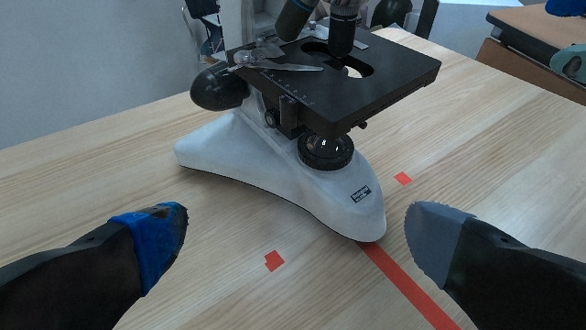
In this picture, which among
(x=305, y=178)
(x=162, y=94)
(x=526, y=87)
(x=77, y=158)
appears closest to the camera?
(x=305, y=178)

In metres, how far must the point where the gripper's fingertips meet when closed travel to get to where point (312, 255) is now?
0.217

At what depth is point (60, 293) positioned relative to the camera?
7.1 centimetres

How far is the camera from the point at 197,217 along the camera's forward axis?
0.359 meters

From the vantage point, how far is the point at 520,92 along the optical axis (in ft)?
1.856

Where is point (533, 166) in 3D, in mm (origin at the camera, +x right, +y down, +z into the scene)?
(358, 2, 425)

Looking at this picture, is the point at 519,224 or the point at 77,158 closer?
the point at 519,224

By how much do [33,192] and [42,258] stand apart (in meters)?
0.431

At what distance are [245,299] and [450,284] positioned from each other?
23.7 centimetres

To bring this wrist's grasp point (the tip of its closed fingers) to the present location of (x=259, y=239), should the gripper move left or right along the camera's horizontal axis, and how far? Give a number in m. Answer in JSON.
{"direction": "left", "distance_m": 0.041}

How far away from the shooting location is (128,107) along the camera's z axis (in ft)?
4.127

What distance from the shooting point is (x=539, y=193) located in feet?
1.275

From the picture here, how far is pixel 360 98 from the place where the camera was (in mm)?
212

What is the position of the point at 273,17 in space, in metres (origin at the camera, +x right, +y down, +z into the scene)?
(-0.022, -0.167, 0.324)

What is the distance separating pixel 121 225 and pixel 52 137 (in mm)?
506

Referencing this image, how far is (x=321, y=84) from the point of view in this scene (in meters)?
0.225

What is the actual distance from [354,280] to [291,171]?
0.140 metres

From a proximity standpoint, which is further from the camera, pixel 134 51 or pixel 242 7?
pixel 134 51

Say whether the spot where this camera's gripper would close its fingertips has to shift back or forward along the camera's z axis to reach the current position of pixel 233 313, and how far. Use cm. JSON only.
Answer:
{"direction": "forward", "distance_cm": 15.6}

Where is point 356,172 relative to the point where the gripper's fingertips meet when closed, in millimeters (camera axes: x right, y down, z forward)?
(72, -10, 200)

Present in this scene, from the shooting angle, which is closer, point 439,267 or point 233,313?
point 439,267

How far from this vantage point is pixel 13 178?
40.1 centimetres

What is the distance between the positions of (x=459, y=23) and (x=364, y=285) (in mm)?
1290

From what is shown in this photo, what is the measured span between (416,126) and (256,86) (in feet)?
1.118

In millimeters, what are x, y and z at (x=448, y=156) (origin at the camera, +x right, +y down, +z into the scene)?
(239, -13, 438)

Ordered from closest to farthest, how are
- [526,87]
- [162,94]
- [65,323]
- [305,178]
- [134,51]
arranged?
[65,323] → [305,178] → [526,87] → [134,51] → [162,94]

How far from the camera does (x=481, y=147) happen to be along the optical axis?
0.453m
